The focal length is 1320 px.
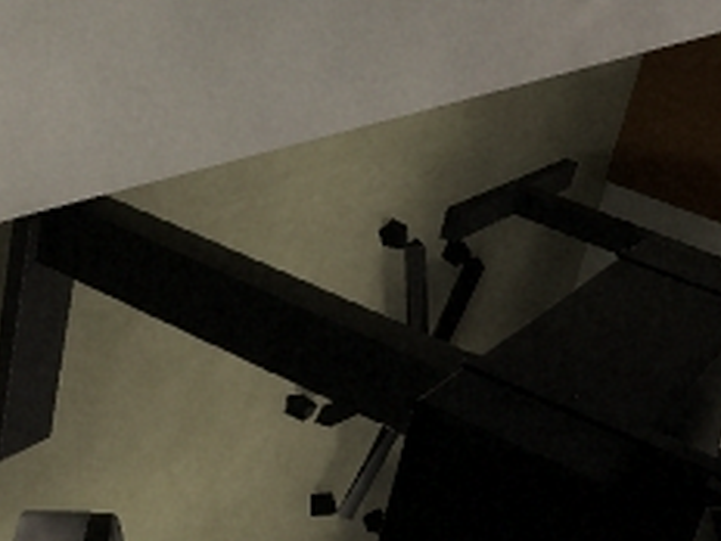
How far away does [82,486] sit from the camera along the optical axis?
1.887m

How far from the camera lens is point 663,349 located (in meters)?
0.865

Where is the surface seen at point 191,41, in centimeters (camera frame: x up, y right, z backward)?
(1.1, -0.8, -6.5)

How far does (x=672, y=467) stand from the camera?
890mm

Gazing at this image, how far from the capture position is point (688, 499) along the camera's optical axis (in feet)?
3.385

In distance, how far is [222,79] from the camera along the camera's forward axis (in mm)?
69

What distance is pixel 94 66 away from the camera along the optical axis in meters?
0.059

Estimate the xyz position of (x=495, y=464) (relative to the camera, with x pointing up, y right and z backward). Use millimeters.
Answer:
(-102, 71, -704)

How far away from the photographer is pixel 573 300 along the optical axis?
913 mm

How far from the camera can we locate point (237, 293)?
1.308 metres

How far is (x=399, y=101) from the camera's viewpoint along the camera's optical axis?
0.089 metres

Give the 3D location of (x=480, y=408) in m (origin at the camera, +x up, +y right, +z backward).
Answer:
(-0.075, 0.065, -0.727)
